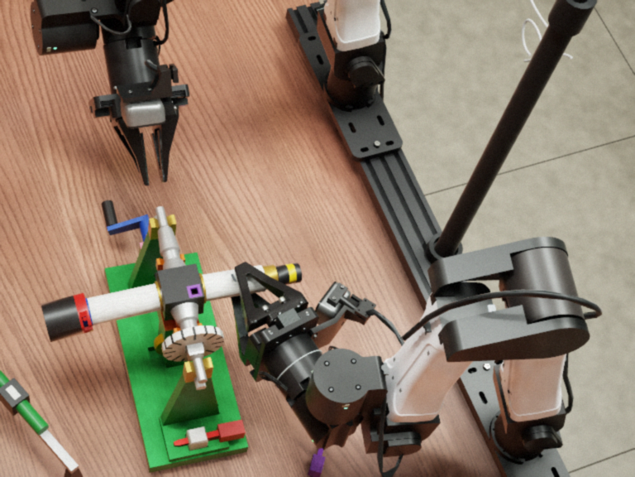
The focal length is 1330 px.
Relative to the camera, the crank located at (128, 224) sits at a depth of 156 cm.
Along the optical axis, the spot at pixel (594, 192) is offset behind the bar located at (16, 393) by 126 cm.
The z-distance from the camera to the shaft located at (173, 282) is 138 cm.
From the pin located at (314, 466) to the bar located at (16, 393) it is 34 cm.
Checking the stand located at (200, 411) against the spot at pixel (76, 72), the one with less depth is the stand located at (200, 411).
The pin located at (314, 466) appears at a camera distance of 149 cm.
